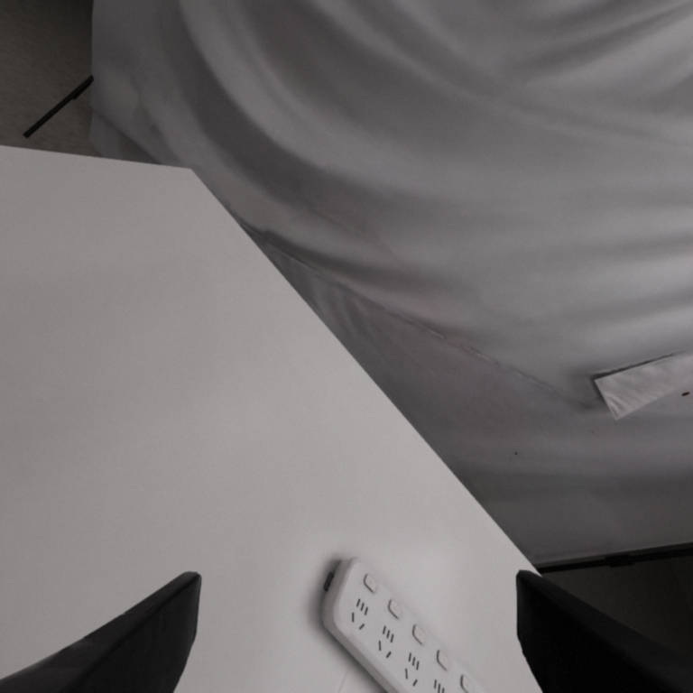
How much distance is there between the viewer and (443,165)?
845 millimetres

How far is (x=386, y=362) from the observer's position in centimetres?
121.9

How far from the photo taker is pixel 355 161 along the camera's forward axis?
937 mm

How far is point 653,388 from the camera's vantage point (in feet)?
2.748

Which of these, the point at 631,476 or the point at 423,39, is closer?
the point at 423,39

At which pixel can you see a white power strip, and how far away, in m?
(389,659), 0.320 m

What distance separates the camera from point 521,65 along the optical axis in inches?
28.38

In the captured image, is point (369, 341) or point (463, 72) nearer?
point (463, 72)

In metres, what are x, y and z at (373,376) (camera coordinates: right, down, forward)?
(0.110, 0.125, 1.273)

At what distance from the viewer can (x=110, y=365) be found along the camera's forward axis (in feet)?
1.082

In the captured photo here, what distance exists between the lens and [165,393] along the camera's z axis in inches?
13.79

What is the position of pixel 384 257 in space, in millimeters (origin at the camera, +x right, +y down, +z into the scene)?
(127, -294, 1018)

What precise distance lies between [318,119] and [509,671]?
1.314 m

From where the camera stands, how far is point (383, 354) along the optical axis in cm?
121.1

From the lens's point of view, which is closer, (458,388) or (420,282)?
(420,282)

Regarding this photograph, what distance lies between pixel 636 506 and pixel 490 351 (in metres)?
0.649

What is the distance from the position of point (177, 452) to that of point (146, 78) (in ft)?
5.107

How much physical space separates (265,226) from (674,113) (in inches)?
45.50
